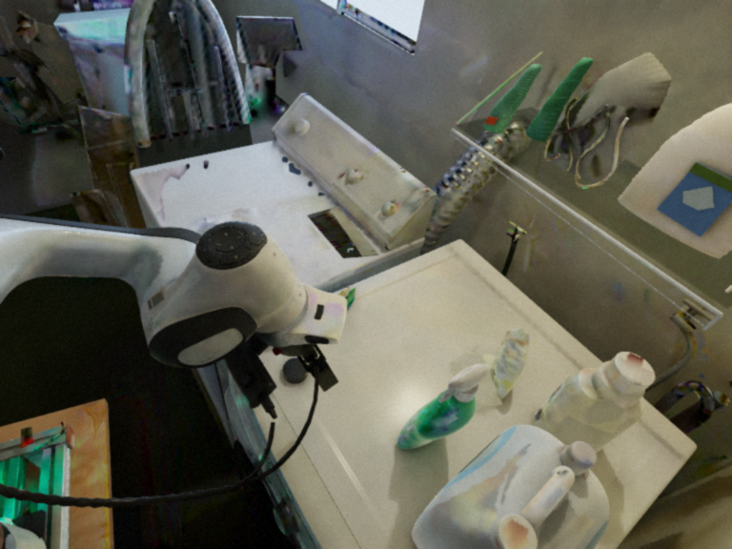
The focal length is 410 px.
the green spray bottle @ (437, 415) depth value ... 64 centimetres
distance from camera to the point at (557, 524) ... 47 centimetres
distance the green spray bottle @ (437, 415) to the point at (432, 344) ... 27 centimetres
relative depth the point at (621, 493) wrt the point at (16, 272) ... 36 centimetres
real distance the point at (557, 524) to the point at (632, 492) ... 38 centimetres
